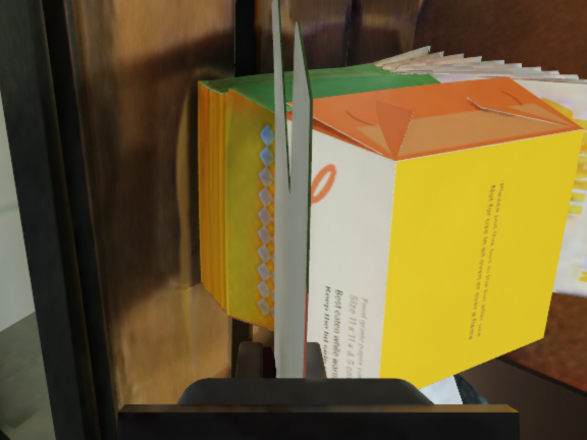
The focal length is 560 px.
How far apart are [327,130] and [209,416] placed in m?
0.155

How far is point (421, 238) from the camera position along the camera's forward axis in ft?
0.607

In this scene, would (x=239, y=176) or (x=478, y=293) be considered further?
(x=239, y=176)

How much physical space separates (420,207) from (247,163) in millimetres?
84

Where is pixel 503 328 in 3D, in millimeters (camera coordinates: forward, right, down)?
(225, 83, 43)

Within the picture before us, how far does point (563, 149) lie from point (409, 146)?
0.068 meters

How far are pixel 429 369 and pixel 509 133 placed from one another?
89mm

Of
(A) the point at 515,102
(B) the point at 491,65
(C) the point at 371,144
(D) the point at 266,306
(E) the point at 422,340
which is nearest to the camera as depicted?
(C) the point at 371,144

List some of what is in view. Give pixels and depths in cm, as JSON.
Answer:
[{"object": "box", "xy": [403, 275], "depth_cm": 18.6}]

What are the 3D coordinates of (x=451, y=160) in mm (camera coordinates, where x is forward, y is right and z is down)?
(181, 50, -19)

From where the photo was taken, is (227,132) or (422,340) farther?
(227,132)

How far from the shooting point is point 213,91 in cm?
25.2

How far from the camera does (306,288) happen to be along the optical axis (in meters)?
0.062

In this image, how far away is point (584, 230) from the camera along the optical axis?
29.4cm

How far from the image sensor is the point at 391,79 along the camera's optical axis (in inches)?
10.62

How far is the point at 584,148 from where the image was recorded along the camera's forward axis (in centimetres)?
27.8

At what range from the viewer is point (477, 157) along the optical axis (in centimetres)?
18.7

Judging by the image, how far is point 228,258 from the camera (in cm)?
26.2
